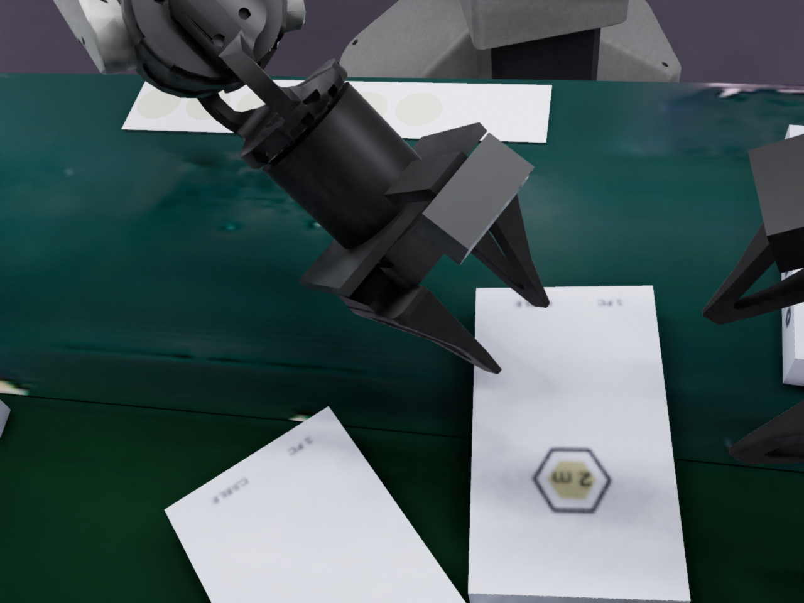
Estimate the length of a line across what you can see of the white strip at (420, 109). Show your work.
Physical size ≈ 3.8 cm
Opposite edges: (395, 109), (442, 109)
Apparent size = 442 - 395 = 47 px
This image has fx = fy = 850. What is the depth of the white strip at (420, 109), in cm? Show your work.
Depth = focal length × physical size / apparent size = 850 × 3.8 / 47 = 68.7 cm
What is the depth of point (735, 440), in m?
0.491
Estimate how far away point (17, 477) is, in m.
0.537
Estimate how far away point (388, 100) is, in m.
0.691
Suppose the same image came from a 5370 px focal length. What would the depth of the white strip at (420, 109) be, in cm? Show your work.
Depth = focal length × physical size / apparent size = 5370 × 3.8 / 47 = 434.2 cm
